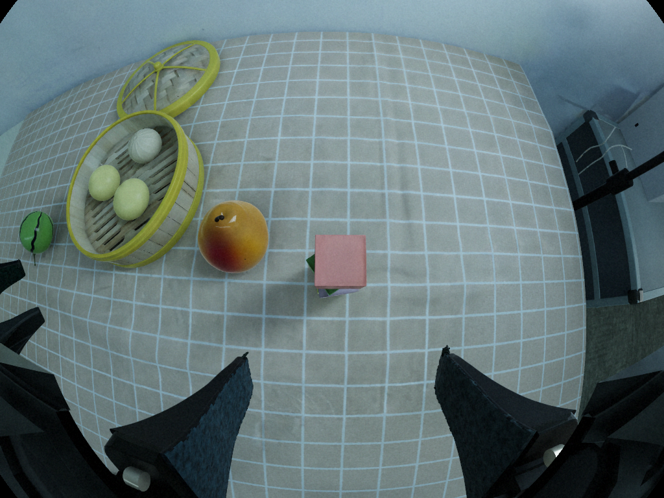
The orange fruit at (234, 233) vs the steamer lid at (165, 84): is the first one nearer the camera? yes
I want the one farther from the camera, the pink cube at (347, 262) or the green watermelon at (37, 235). That would be the green watermelon.
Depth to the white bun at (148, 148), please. 30 centimeters, roughly.
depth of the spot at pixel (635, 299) Roughly 35 centimeters.
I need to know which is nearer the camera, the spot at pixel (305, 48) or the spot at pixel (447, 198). The spot at pixel (447, 198) sits closer.
